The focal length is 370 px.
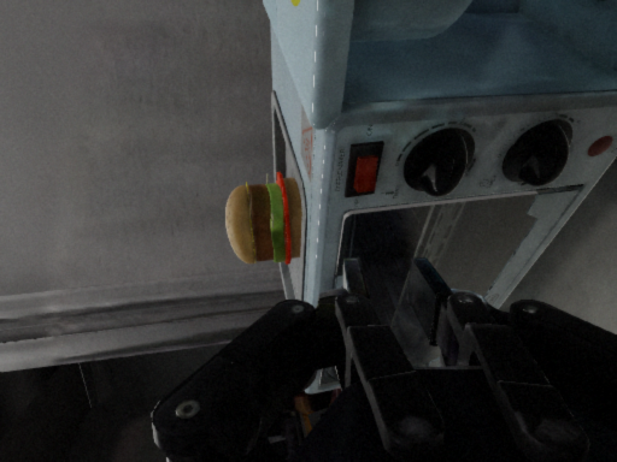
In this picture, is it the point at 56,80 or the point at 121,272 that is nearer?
the point at 56,80

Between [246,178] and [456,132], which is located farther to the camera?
[246,178]

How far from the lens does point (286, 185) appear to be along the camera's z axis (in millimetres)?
302

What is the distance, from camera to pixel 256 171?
115.9 cm

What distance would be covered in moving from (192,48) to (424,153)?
1.050 metres

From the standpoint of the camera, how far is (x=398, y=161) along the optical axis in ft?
0.591

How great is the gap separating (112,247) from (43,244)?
0.611 ft

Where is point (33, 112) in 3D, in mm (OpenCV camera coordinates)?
(-744, -321, 1006)

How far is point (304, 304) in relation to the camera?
0.122 meters

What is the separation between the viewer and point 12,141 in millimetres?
1015

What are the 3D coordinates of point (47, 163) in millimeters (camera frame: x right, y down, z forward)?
(-733, -191, 1045)

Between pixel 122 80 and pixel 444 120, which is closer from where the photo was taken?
pixel 444 120

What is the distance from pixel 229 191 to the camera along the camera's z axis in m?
1.163

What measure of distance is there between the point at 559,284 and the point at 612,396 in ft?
0.763

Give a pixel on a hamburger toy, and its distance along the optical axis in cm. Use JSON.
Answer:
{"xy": [264, 232], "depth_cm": 29.3}

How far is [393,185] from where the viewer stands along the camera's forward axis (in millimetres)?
191

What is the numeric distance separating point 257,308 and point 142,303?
374mm

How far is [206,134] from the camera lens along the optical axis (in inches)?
43.42
